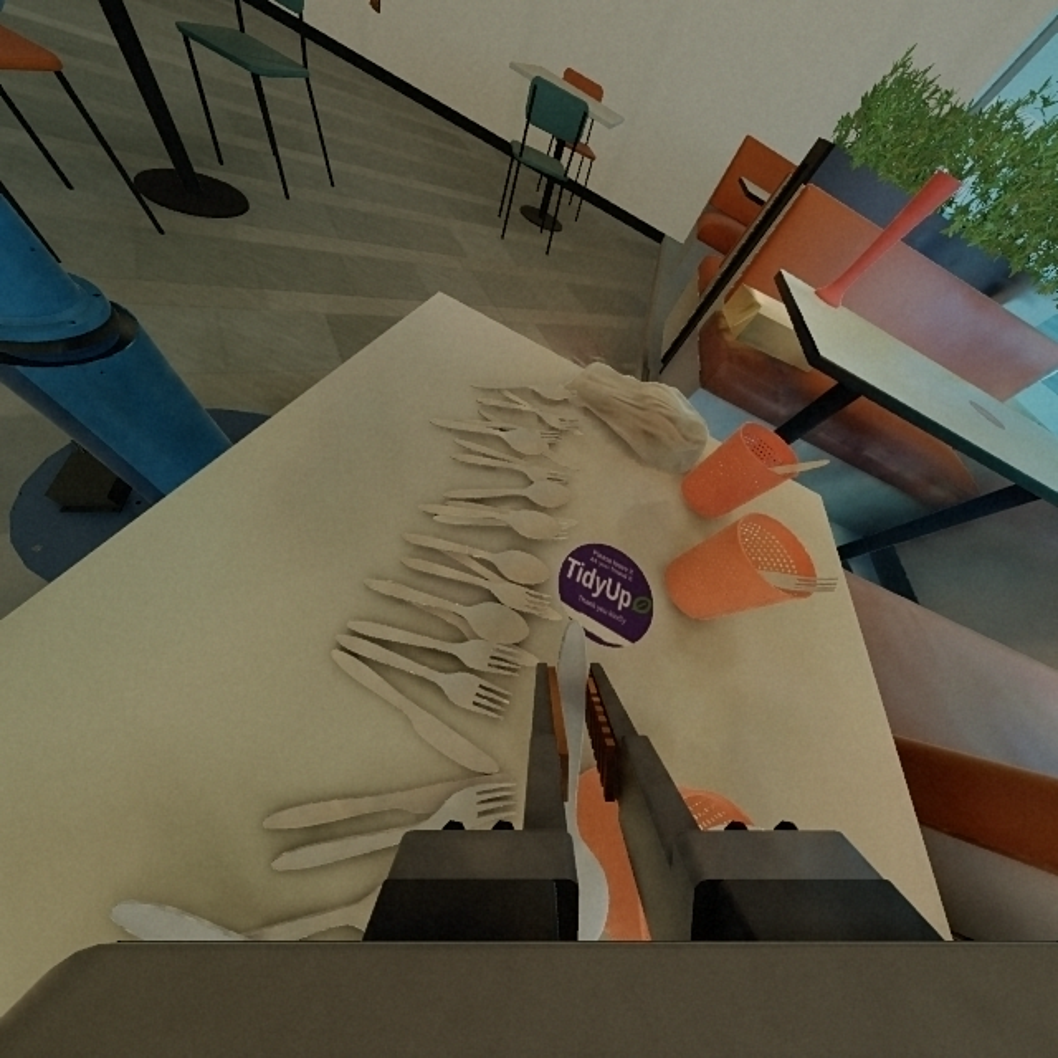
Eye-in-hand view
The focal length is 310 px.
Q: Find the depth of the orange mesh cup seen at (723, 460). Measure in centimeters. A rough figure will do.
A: I'd say 40 cm.
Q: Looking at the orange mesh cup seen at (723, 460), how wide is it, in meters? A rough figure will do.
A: It's about 0.08 m across.
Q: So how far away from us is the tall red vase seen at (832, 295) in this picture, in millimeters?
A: 960 mm.
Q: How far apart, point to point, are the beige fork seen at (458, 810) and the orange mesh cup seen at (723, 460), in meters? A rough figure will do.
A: That's roughly 0.45 m.
